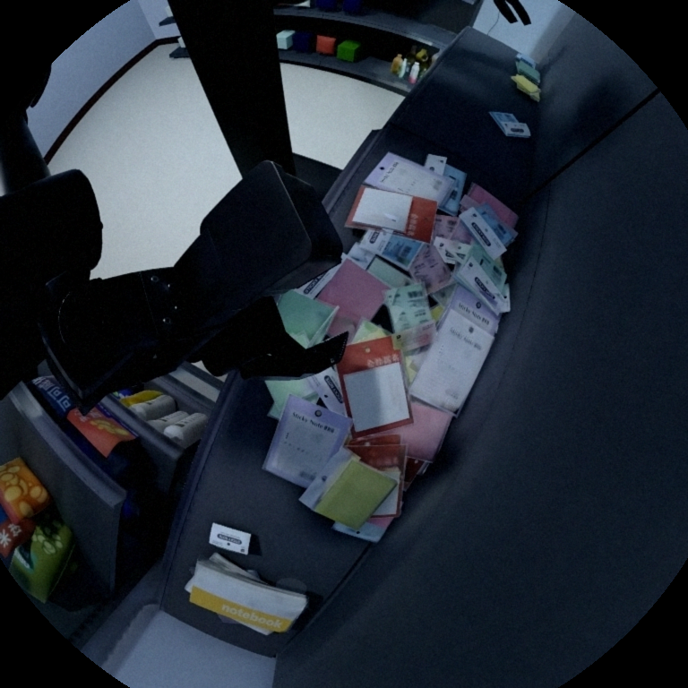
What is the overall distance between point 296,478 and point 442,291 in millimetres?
344

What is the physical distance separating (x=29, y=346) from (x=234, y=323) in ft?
0.440

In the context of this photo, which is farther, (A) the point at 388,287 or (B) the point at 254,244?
(A) the point at 388,287

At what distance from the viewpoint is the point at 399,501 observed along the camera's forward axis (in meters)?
0.369

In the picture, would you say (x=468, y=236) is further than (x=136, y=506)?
No

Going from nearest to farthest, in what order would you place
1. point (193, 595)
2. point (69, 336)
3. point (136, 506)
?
point (69, 336), point (193, 595), point (136, 506)

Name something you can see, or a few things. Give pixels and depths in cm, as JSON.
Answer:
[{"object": "purple note pack", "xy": [306, 431], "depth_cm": 36.3}, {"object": "blue note pack", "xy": [507, 124], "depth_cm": 42.1}, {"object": "yellow note pack", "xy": [334, 500], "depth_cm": 35.3}, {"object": "pink note pack", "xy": [424, 435], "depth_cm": 37.2}]

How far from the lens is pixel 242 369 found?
0.199 meters

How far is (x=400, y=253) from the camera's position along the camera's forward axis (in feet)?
1.222

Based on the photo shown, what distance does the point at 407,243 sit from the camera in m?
0.374

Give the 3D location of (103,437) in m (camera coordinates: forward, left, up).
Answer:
(0.430, 0.531, -0.207)

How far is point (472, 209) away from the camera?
382mm

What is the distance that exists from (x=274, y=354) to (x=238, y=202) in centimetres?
16.1

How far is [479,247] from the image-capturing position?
0.375 metres

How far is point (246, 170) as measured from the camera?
2.866 ft

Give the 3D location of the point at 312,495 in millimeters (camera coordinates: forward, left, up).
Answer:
(360, 46, -219)

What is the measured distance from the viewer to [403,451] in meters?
0.362

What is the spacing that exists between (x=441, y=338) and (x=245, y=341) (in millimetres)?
278
